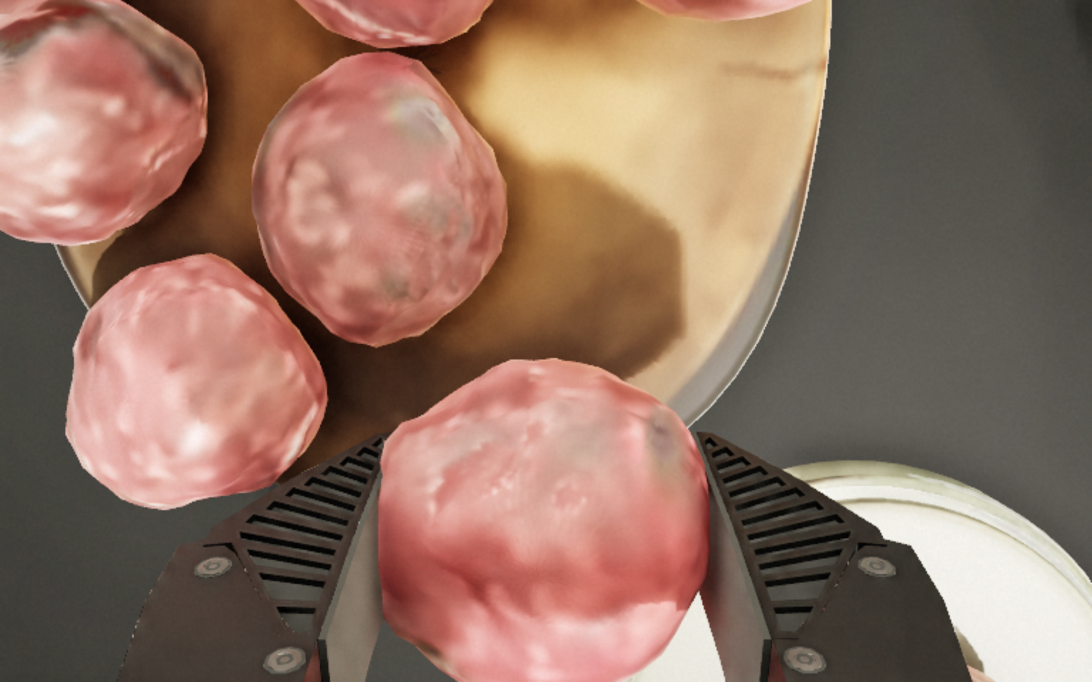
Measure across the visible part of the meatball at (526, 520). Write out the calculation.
True size ≈ 5.9 cm
Endpoints: (378, 520), (709, 520)
Size in pixels = 709 - 378 = 331 px
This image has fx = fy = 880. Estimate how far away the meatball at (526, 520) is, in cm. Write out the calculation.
Distance = focal length × true size / size in pixels = 880 × 5.9 / 331 = 15.7 cm
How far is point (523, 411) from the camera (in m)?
0.16
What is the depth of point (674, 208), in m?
0.23
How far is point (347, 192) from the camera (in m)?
0.19
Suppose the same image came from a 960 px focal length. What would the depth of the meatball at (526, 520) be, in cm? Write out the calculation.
Distance = focal length × true size / size in pixels = 960 × 5.9 / 331 = 17.1 cm
